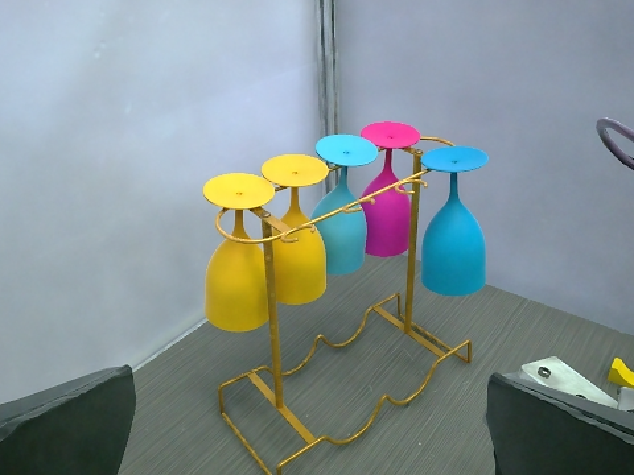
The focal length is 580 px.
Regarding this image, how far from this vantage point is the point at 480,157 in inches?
26.23

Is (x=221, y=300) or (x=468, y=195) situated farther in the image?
(x=468, y=195)

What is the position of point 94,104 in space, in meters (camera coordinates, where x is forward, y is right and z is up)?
(0.731, -0.284, 0.169)

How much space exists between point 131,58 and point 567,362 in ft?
2.453

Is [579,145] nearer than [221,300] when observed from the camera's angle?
No

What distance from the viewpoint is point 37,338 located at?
0.759 meters

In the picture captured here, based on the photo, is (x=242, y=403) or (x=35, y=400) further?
(x=242, y=403)

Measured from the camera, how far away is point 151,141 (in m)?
0.819

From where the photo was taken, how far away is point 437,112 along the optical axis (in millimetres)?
997

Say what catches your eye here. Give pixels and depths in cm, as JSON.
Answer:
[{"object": "gold wine glass rack", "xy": [307, 436], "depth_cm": 70.1}, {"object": "blue wine glass", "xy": [346, 153], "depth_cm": 70.0}]

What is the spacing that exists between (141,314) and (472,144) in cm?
61.1

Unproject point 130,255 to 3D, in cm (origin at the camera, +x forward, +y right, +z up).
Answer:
(84.6, -27.6, -2.6)

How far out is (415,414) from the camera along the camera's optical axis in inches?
30.73

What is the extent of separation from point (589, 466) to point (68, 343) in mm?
816

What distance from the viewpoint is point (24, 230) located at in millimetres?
702

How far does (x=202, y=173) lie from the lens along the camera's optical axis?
917 mm

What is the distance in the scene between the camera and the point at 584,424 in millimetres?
95

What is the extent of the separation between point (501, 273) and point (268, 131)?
0.494 m
